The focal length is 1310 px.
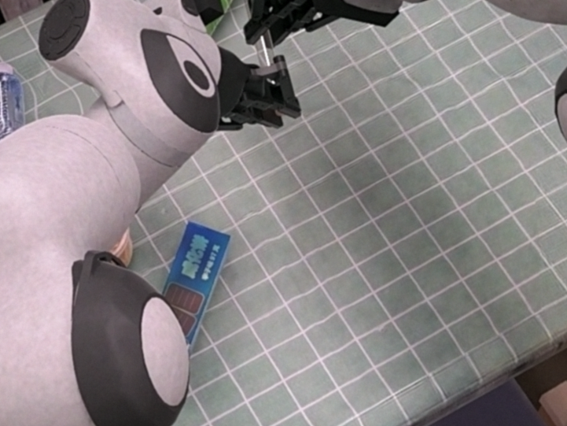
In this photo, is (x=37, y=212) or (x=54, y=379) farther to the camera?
(x=37, y=212)

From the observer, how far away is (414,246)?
153.1 cm

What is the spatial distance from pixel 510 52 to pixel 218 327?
50.8cm

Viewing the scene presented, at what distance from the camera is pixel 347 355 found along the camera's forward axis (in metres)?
1.475

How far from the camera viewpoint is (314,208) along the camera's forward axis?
155.5 centimetres

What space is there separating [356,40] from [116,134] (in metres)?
0.592

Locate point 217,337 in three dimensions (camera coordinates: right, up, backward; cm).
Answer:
(-7.5, -14.1, -148.9)

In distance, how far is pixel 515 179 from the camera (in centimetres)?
156.5

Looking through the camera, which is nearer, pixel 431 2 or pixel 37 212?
pixel 37 212

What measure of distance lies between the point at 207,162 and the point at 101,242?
70.7 centimetres

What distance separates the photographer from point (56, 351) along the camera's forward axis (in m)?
0.769

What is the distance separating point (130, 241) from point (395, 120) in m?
0.356

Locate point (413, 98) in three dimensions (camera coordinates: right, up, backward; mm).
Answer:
(159, 140, -1614)

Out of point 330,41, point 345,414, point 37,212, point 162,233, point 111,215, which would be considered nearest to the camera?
point 37,212

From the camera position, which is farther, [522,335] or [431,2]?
[431,2]

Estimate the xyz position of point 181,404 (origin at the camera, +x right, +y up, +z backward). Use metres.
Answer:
(-0.063, -0.118, -0.809)

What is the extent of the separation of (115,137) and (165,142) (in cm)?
18.2

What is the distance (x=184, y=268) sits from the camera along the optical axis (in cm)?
147.5

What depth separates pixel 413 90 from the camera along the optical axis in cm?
161.8

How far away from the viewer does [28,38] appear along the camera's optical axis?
5.471 ft

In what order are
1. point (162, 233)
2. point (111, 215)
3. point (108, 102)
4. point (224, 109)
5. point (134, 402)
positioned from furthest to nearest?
point (162, 233) > point (224, 109) > point (108, 102) > point (111, 215) > point (134, 402)

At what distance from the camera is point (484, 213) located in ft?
5.074

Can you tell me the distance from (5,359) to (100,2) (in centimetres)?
45.4
